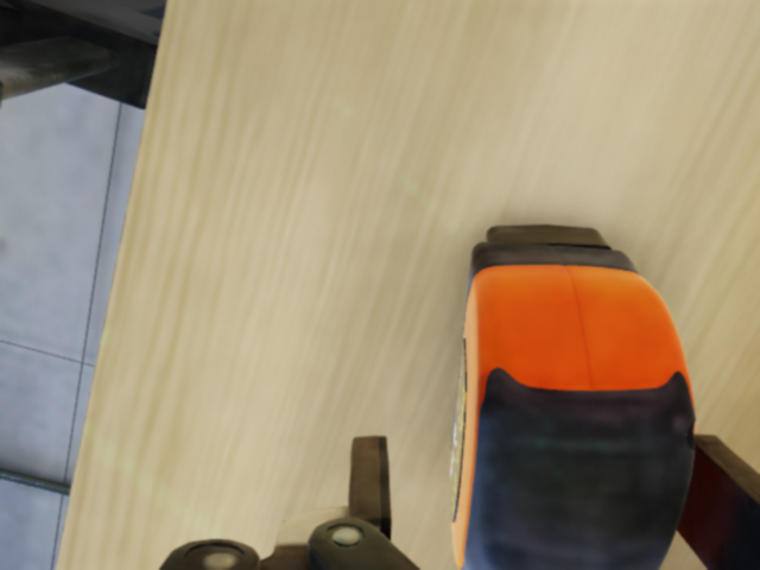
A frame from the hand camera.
pixel 692,105 ahead of fingertips along the gripper's axis:
3.9 cm
pixel 192,20 ahead of fingertips along the gripper's axis:
4.6 cm
pixel 568,8 ahead of fingertips along the gripper's axis:
3.8 cm
pixel 568,8 left/right from fingers:
right 1.5 cm
jaw alignment to pixel 692,105:
right 4.8 cm, then up 7.8 cm
